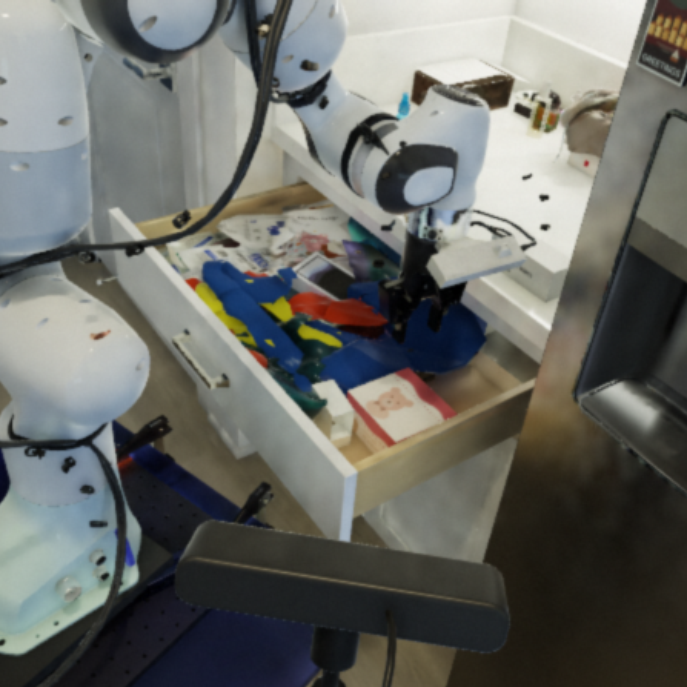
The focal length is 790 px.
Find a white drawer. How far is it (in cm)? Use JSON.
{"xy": [257, 403], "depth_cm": 117.8}
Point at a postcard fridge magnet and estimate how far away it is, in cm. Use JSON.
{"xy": [681, 31], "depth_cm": 73.9}
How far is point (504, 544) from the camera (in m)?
1.251
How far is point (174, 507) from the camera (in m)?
1.056
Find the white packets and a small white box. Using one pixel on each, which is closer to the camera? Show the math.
White packets: at (265, 228), depth: about 157.8 cm
Small white box: at (345, 423), depth: about 120.8 cm
Compare the depths: 120.8 < 157.8
Closer to the camera: small white box
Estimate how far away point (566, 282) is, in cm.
98.0
